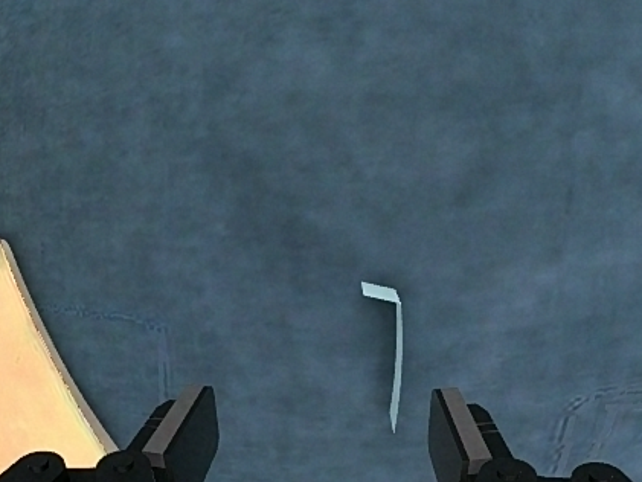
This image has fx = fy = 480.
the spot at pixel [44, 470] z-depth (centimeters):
8.0
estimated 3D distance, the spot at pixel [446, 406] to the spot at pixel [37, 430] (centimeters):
22.5
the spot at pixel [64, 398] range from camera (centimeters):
21.2
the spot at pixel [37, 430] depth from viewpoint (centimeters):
21.8
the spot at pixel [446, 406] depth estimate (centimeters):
11.4
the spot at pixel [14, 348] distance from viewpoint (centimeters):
21.0
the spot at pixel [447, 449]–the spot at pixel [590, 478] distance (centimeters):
3.7
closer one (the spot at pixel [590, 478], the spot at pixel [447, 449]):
spot at pixel [590, 478]
